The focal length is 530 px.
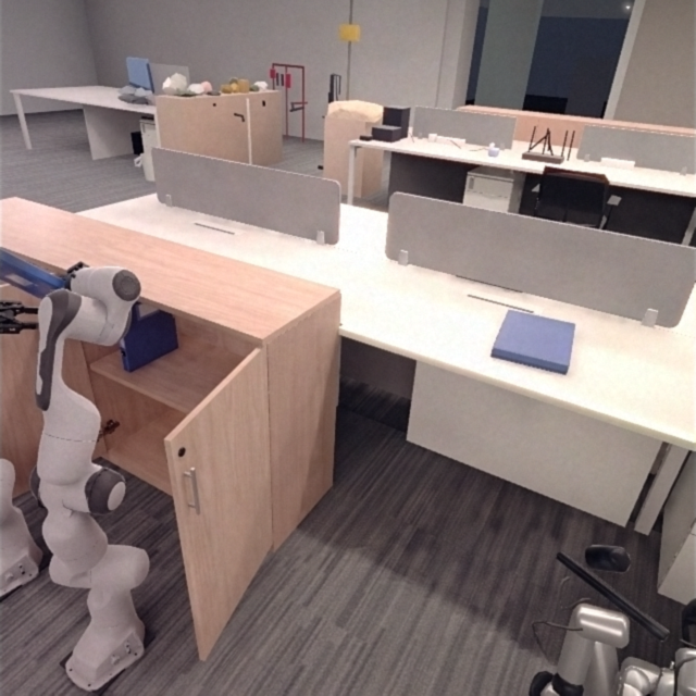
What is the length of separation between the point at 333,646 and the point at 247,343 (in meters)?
1.11

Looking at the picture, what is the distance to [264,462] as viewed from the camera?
165.6 cm

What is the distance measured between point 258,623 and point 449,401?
1.11m

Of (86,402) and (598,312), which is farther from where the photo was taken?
(598,312)

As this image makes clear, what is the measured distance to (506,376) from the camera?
1610 millimetres

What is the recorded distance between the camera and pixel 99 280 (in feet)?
3.84

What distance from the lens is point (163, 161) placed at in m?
2.85

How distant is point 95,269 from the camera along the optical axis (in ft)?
4.04

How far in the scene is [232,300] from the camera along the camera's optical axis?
1652 millimetres

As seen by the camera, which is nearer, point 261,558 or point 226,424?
point 226,424

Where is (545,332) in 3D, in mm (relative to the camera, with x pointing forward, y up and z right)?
(1800, 53, 666)

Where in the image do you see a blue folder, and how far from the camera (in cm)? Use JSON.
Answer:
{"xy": [522, 346], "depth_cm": 170.7}

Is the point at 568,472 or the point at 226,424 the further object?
the point at 568,472

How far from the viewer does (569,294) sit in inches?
80.85

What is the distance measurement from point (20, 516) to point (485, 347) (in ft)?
5.27

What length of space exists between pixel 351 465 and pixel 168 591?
87.7cm

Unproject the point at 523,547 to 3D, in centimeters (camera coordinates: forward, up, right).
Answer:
(198.9, -74.4, 65.5)

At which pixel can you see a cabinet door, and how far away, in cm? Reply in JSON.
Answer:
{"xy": [225, 554], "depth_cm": 151.3}

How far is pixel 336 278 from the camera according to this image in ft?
7.21
